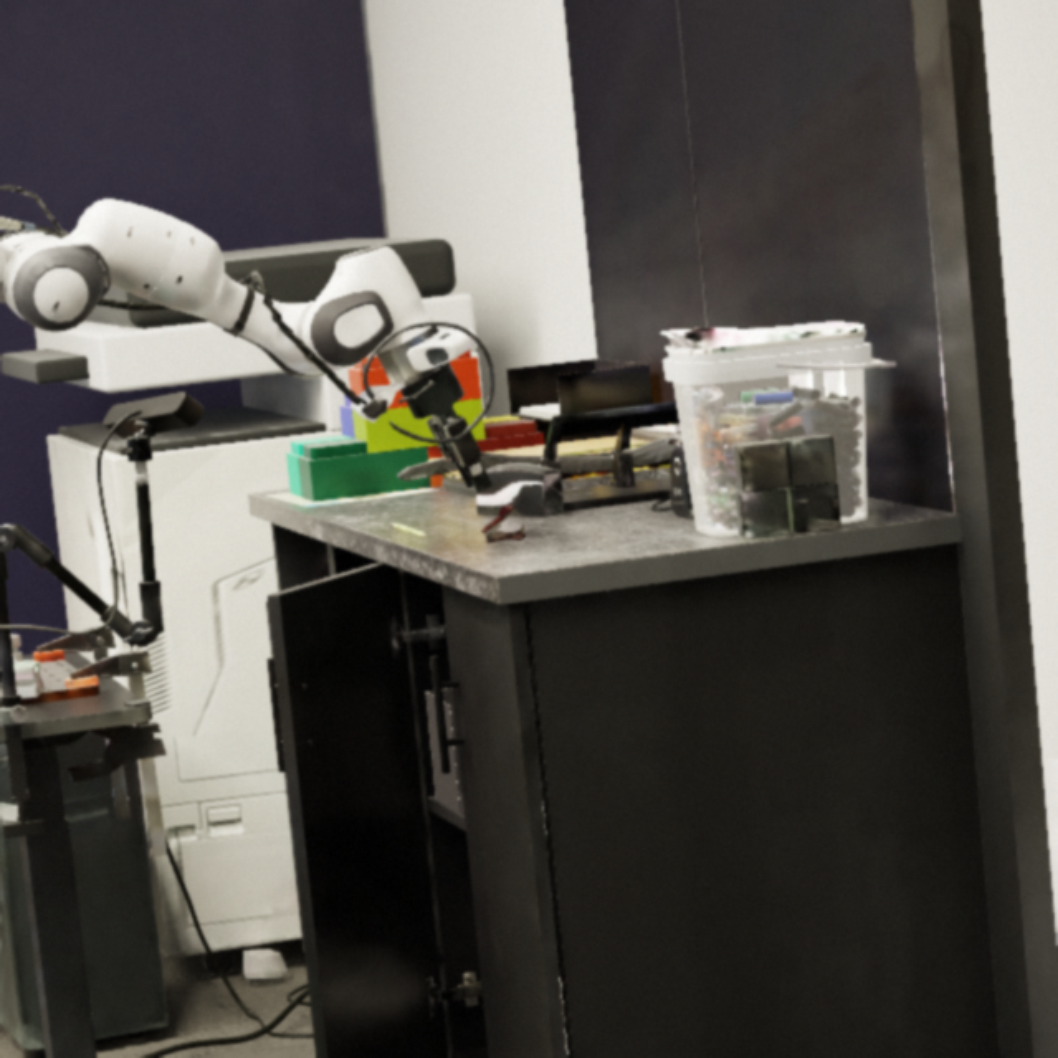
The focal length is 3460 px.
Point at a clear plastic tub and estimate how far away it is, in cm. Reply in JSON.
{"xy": [718, 392], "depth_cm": 437.9}
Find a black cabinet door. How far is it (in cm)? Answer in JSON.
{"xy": [506, 919], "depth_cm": 445.4}
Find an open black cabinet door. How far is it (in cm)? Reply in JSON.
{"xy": [339, 838], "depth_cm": 469.3}
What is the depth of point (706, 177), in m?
5.17
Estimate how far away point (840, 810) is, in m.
4.42
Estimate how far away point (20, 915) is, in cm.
552.9
